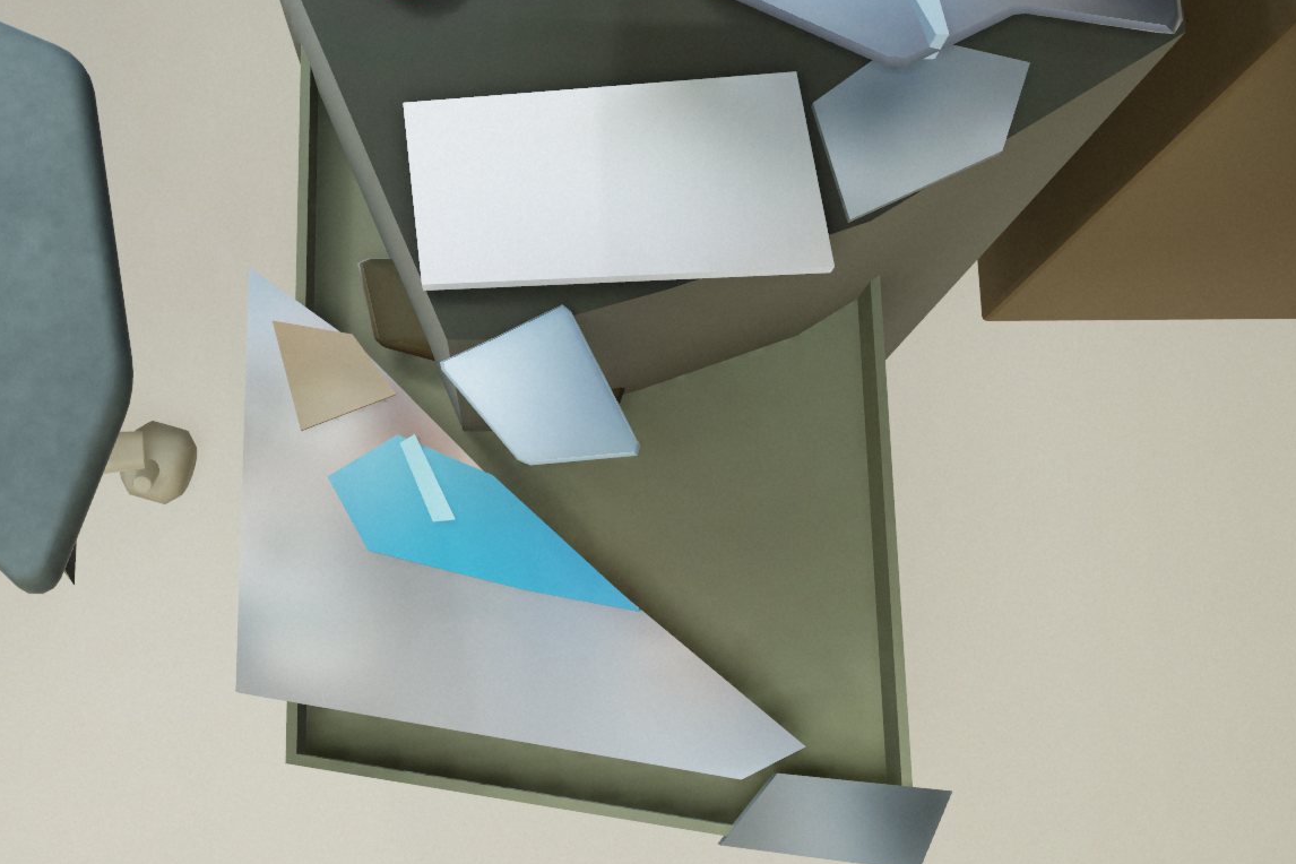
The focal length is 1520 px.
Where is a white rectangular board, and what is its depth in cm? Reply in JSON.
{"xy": [739, 213], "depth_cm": 60.5}
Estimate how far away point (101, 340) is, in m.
0.542
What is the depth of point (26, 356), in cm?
53.8
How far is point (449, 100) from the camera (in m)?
0.610
